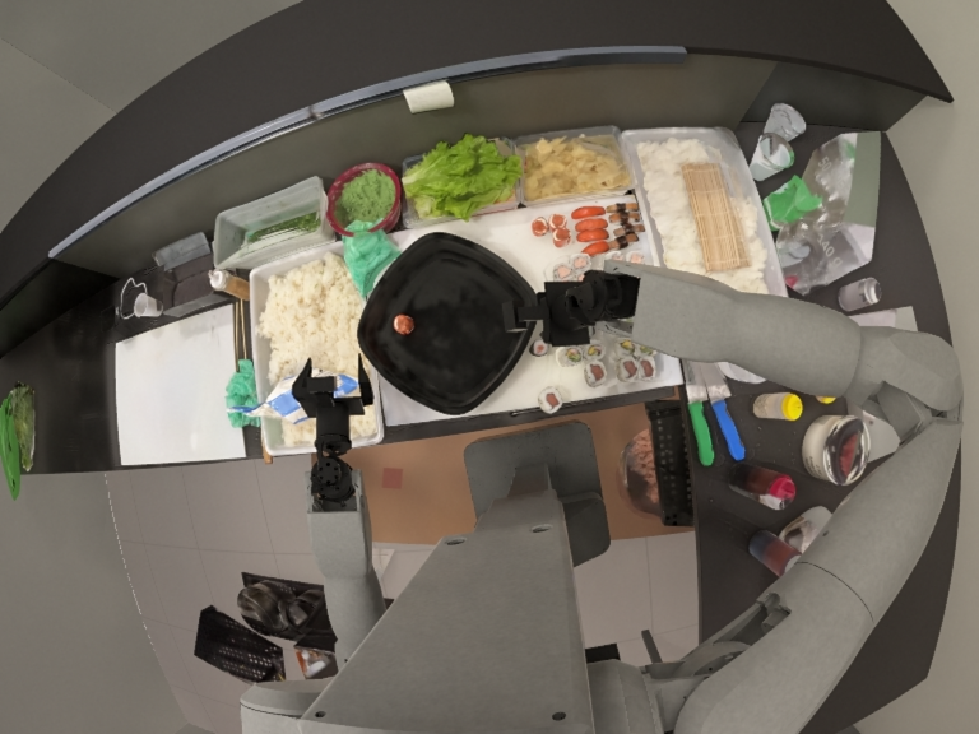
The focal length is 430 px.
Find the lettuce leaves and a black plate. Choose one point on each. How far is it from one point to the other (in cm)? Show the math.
Lettuce leaves: pixel (453, 189), depth ~ 77.1 cm
Black plate: pixel (481, 353), depth ~ 82.5 cm
Gap across the image ~ 32.2 cm
Depth gap = 82.5 - 77.1 = 5.4 cm
Distance = sqrt(gap across the image**2 + depth gap**2) = sqrt(32.2**2 + 5.4**2) = 32.6 cm
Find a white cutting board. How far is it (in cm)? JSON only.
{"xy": [168, 400], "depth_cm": 96.5}
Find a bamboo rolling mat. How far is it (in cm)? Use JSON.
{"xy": [713, 204], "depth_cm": 79.7}
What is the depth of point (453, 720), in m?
0.185
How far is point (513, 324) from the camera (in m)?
0.605
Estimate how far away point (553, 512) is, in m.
0.809
